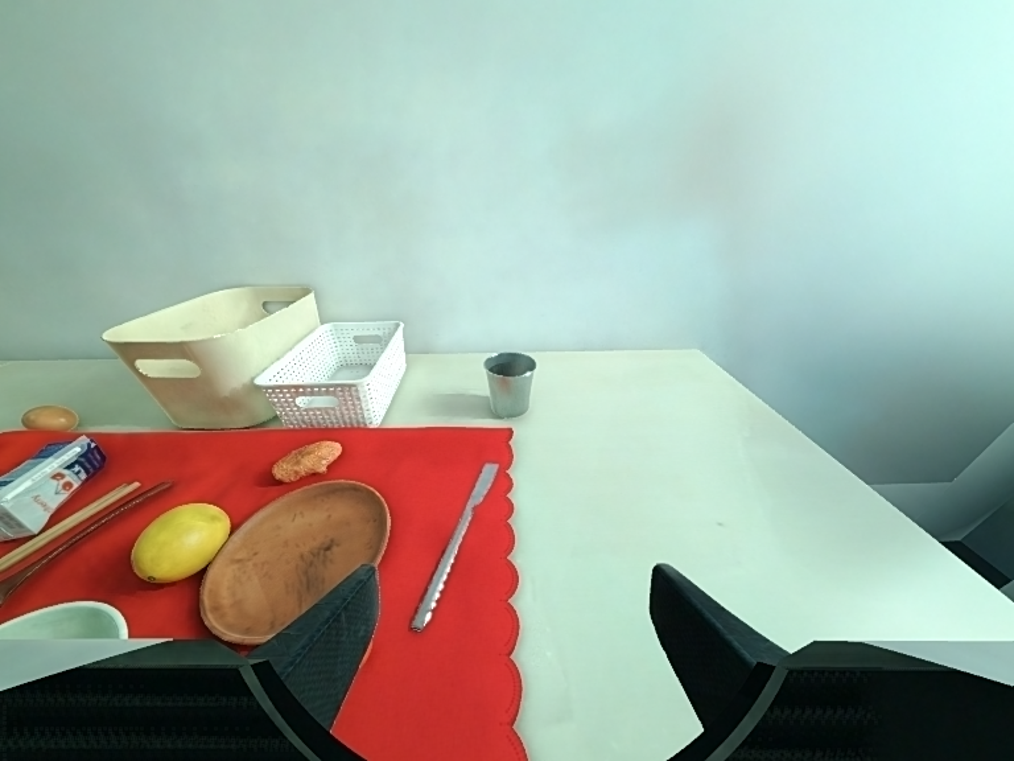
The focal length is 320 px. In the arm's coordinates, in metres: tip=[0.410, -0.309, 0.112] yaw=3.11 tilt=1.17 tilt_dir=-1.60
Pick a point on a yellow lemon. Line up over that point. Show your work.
Yellow lemon: at (167, 551)
Spot straight below the gripper: (512, 725)
Error right in the picture ≈ -0.278 m
Error up in the picture ≈ 0.090 m
Picture right, in the arm's axes = (cos(yaw), sin(yaw)) = (cos(3.11), sin(3.11)) = (-1.000, 0.032)
Picture up, in the arm's axes = (-sin(yaw), cos(yaw)) = (-0.032, -1.000)
Move = error right × picture right + error up × picture up = -0.278 × (-1.000, 0.032) + 0.090 × (-0.032, -1.000) = (0.275, -0.099) m
Goal = tip + move = (0.410, -0.309) + (0.275, -0.099) = (0.685, -0.408) m
Length of the move = √(0.275² + (-0.099)²) = 0.292 m
Lined up already (within 0.02 m)? 0.292 ≥ 0.02, so no
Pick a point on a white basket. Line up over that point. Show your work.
White basket: at (345, 397)
Spot straight below the gripper: (512, 725)
Error right in the picture ≈ -0.214 m
Error up in the picture ≈ 0.289 m
Picture right, in the arm's axes = (cos(yaw), sin(yaw)) = (cos(3.11), sin(3.11)) = (-1.000, 0.032)
Picture up, in the arm's axes = (-sin(yaw), cos(yaw)) = (-0.032, -1.000)
Move = error right × picture right + error up × picture up = -0.214 × (-1.000, 0.032) + 0.289 × (-0.032, -1.000) = (0.205, -0.296) m
Goal = tip + move = (0.410, -0.309) + (0.205, -0.296) = (0.615, -0.605) m
Length of the move = √(0.205² + (-0.296)²) = 0.360 m
Lined up already (within 0.02 m)? 0.360 ≥ 0.02, so no
